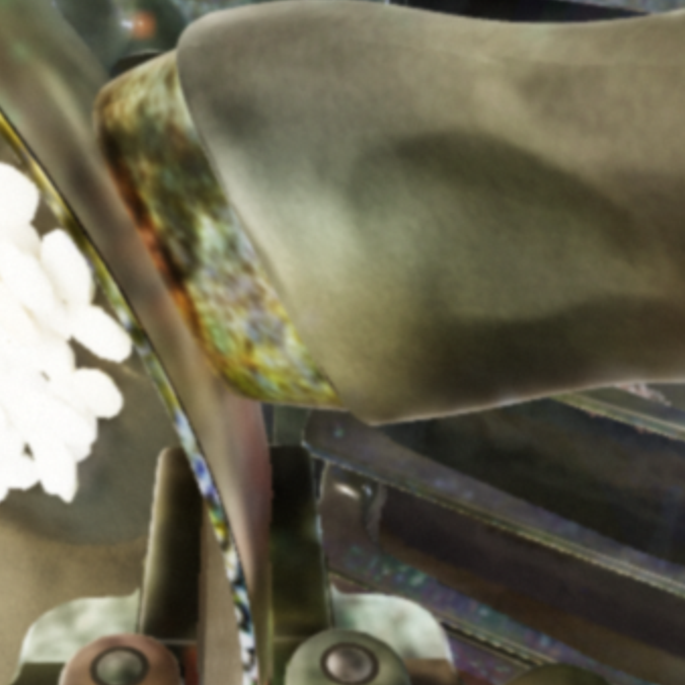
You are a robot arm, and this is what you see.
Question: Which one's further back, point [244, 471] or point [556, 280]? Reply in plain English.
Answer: Farther: point [244, 471]

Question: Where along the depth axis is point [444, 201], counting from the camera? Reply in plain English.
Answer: Roughly 76 mm from the viewpoint.

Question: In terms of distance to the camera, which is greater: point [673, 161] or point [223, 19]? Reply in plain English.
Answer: Point [223, 19] is deeper.

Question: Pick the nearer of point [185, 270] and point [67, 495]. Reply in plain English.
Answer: Point [185, 270] is the nearer one.

